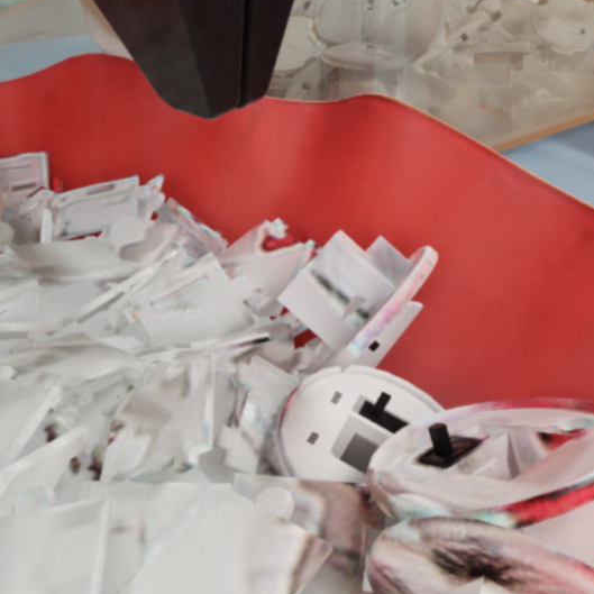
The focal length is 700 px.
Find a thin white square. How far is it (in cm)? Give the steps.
Location: (82, 265)
Edges: (4, 268), (121, 258)
Span in pixels = sqrt((121 - 4)^2 + (268 - 258)^2) = 117 px
Physical span: about 2.2 cm
Distance = focal length * physical span / span in pixels = 700 * 2.2 / 117 = 13.2 cm
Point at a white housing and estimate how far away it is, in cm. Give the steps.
Location: (328, 298)
Edges: (312, 258), (388, 326)
Span in pixels = sqrt((388 - 312)^2 + (326 - 258)^2) = 102 px
Physical span: about 1.8 cm
Distance = focal length * physical span / span in pixels = 700 * 1.8 / 102 = 12.4 cm
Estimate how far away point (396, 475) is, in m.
0.086
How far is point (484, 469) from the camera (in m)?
0.088
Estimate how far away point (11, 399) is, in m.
0.094
